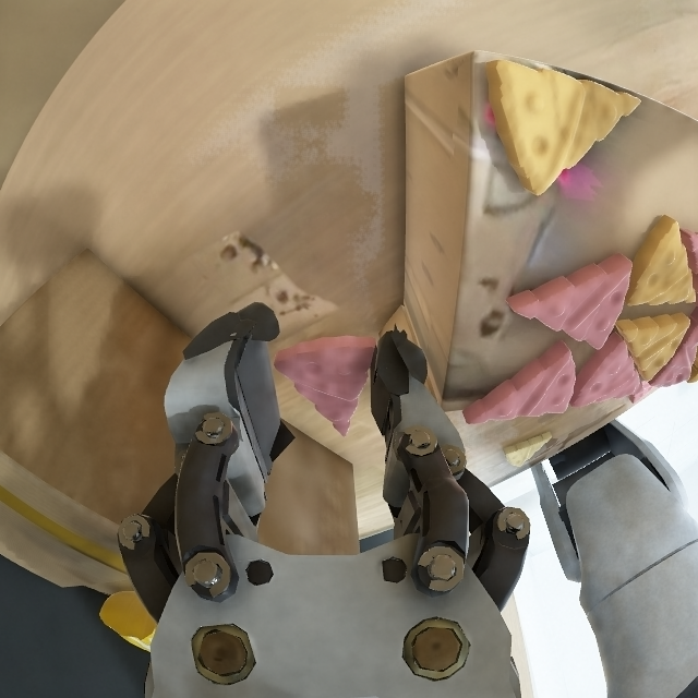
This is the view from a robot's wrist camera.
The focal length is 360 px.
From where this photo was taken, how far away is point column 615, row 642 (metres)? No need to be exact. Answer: Approximately 0.27m
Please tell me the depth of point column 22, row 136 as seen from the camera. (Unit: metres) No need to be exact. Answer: Approximately 0.12m
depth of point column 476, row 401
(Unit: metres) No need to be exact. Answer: Approximately 0.14m
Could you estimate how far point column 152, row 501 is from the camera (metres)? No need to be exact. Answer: Approximately 0.08m
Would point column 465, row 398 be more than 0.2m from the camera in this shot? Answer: Nope
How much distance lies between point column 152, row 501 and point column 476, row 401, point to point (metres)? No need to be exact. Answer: Approximately 0.12m
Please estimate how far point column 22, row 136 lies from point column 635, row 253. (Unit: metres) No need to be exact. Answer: Approximately 0.31m
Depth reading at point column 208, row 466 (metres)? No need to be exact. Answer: Approximately 0.07m
